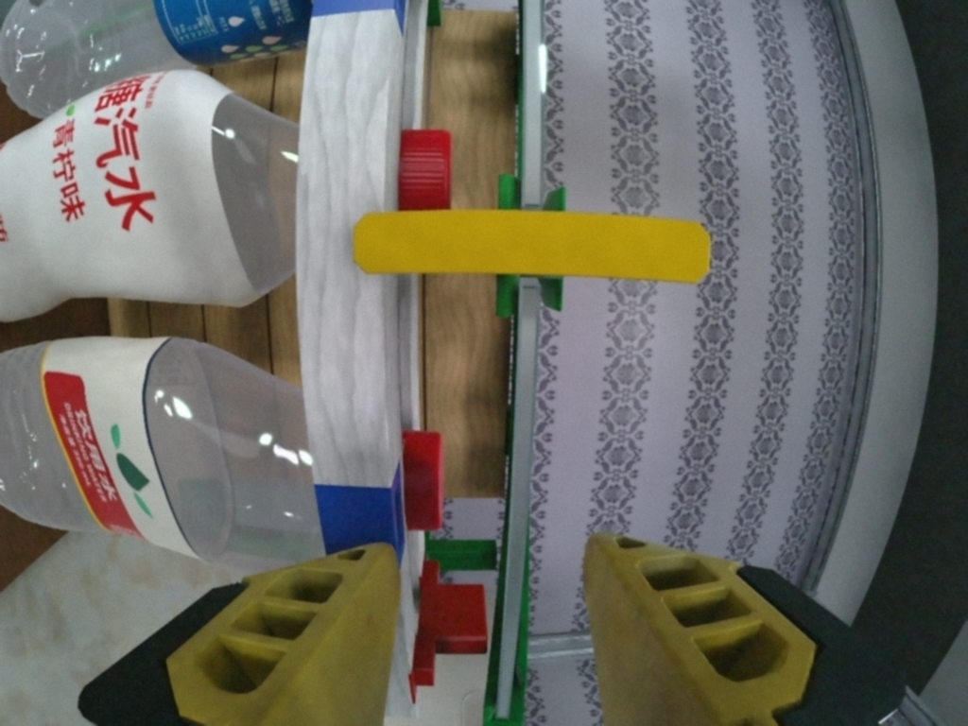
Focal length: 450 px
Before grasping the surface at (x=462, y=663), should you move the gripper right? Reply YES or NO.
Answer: NO
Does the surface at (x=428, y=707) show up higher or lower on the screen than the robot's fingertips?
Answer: lower
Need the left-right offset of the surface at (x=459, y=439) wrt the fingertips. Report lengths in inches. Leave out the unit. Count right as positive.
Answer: -0.7
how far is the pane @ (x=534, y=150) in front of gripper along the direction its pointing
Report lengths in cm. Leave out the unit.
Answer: 1.3
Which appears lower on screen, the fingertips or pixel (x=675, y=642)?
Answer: pixel (x=675, y=642)
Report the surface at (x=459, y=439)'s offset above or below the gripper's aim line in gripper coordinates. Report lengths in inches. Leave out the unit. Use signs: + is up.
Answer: -2.4
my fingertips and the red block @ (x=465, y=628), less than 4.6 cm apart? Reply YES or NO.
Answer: NO
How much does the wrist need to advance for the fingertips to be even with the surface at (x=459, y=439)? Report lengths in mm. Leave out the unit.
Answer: 149
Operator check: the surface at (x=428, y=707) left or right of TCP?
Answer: left
